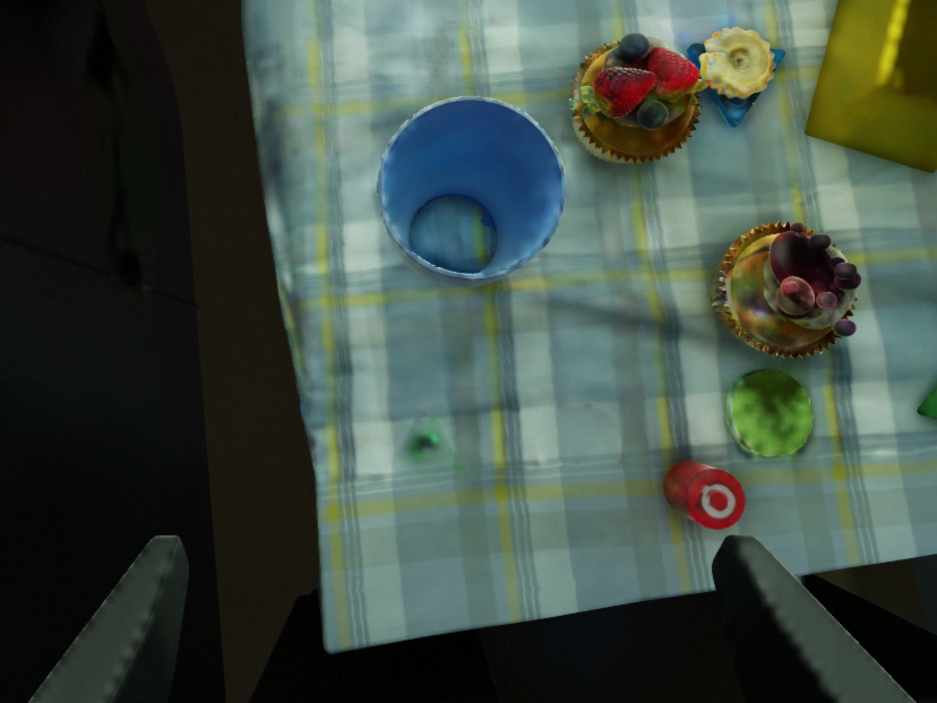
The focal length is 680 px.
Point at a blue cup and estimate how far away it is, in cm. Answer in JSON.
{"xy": [458, 130], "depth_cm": 31.2}
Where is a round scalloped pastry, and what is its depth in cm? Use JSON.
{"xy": [736, 63], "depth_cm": 37.7}
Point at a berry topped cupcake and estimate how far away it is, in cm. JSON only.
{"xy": [779, 291], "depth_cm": 31.1}
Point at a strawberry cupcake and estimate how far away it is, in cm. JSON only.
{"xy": [620, 111], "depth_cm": 32.4}
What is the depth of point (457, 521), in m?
0.358
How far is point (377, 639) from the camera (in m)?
0.350
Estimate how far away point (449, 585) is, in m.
0.353
